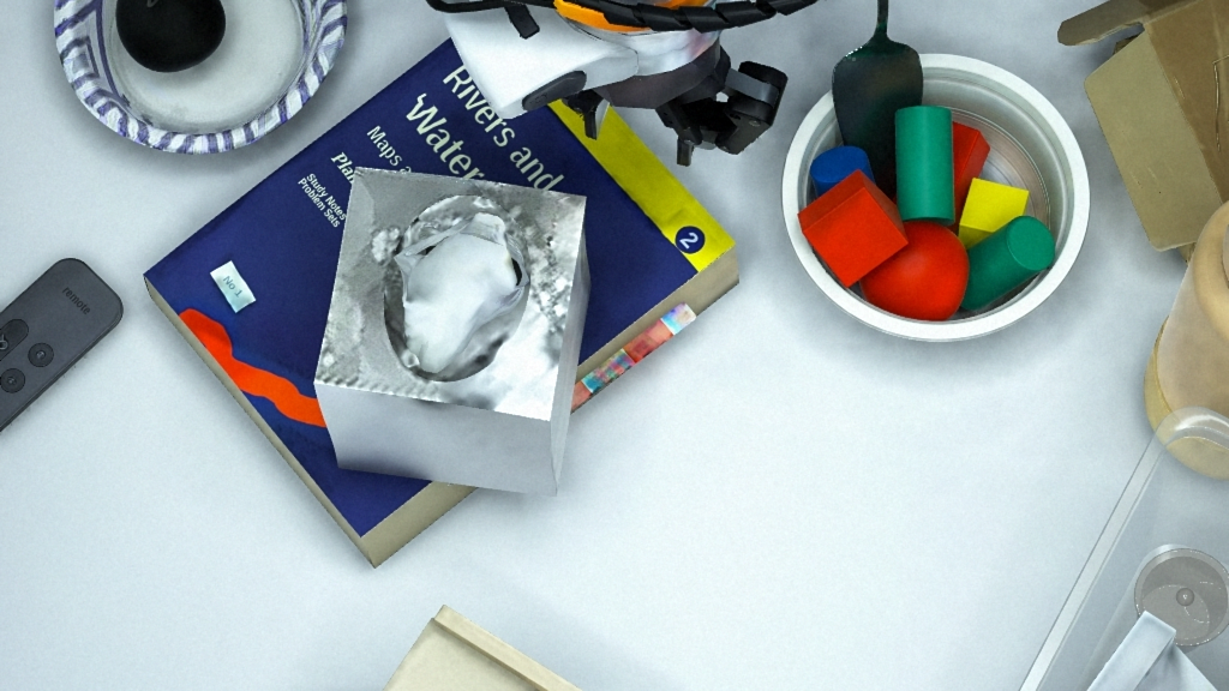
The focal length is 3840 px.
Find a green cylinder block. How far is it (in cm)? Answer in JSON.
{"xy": [930, 126], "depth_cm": 193.2}
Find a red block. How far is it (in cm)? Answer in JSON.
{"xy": [846, 232], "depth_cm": 190.6}
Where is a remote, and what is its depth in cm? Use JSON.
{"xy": [71, 323], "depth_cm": 197.3}
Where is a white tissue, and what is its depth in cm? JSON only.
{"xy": [447, 280], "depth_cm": 175.7}
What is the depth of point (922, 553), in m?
1.94
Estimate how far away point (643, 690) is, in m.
1.92
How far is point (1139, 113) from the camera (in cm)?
194.0
